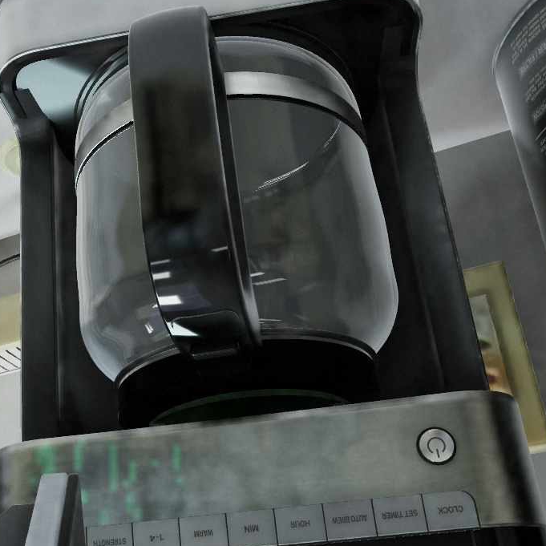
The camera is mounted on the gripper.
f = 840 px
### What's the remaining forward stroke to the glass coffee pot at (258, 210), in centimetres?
Around 18.5 centimetres to go.

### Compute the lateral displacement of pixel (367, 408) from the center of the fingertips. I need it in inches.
I'd say 1.9 inches right.

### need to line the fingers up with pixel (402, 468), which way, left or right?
That's right.

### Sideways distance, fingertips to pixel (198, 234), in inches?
Roughly 0.5 inches left for pixel (198, 234).

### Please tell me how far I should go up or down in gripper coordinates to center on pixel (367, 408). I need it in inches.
In gripper coordinates, the vertical correction needed to align with pixel (367, 408) is 1.4 inches down.

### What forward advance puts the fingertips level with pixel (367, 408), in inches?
Around 4.8 inches to go.

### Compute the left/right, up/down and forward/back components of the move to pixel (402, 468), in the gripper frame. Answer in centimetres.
It's 5.7 centimetres right, 5.2 centimetres down and 10.8 centimetres forward in the gripper's frame.

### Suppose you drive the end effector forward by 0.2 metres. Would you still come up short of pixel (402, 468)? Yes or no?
No

